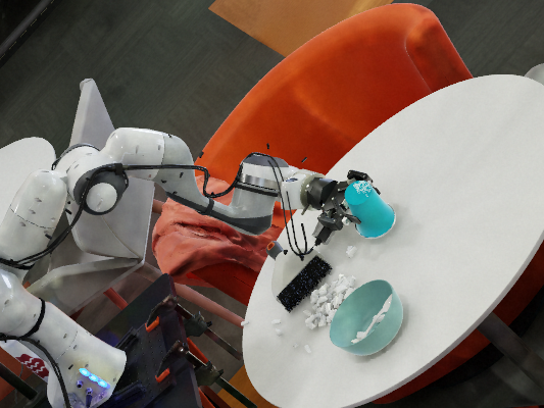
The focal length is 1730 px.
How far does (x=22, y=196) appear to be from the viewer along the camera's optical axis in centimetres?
370.0

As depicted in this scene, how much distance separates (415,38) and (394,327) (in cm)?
104.7

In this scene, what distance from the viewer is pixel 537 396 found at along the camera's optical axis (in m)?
4.32

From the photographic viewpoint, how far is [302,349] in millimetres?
3748

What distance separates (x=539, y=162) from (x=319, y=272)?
0.59 meters

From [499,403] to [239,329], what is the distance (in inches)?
54.04

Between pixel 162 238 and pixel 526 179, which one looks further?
pixel 162 238

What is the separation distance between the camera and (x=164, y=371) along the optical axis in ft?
12.51

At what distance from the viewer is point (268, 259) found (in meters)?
4.11

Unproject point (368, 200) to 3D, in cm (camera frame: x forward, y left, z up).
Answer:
(370.7, -20.8, 0.8)

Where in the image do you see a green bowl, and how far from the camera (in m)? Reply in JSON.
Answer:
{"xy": [362, 305], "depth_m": 3.623}

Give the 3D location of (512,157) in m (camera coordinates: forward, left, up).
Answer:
(3.645, -0.508, 0.098)

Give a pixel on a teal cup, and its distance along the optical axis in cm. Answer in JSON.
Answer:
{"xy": [373, 210], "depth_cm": 372.8}

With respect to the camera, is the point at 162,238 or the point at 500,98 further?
the point at 162,238

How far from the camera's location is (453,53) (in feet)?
14.19

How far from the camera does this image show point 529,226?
344.0 cm

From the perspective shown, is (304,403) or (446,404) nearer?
(304,403)

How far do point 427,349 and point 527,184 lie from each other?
41.2cm

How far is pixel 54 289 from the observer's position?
530.8cm
